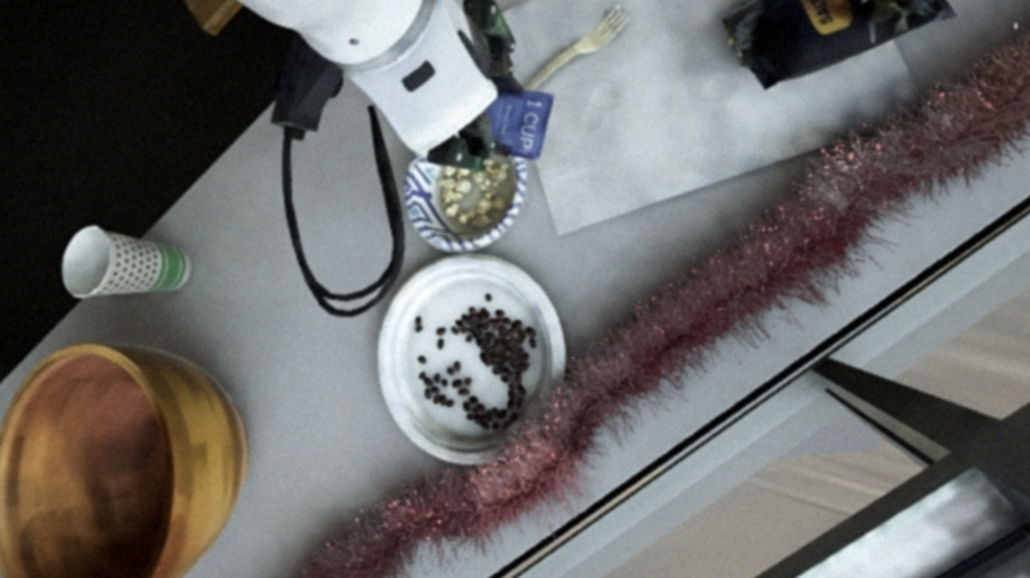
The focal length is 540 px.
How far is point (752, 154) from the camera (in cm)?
52.1
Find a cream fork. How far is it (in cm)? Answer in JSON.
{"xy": [588, 41], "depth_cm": 59.4}
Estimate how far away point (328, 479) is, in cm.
64.1
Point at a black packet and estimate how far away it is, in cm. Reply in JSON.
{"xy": [850, 13], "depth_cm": 44.7}
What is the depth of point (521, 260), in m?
0.59
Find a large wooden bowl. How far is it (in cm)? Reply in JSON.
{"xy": [80, 482], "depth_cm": 68.4}
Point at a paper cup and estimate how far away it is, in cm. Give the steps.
Position in the image: (156, 264)
Opposite edges: (126, 236), (126, 293)
Size in the image = 293 − 236 = 57 px
True size ≈ 7.4 cm
Depth = focal length × true size / size in the image = 540 × 7.4 / 57 = 70.1 cm
